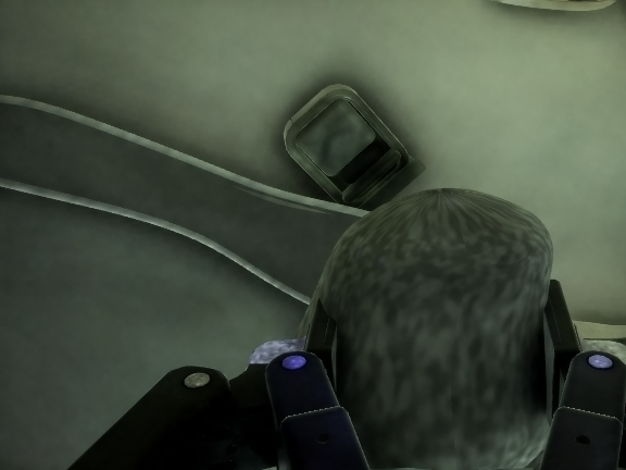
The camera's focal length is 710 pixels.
In this image, the depth of the small rectangular holder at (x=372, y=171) is roughly 12.3 inches.
With respect to the gripper tips, the lateral displacement of the small rectangular holder is 1.0 inches to the left.
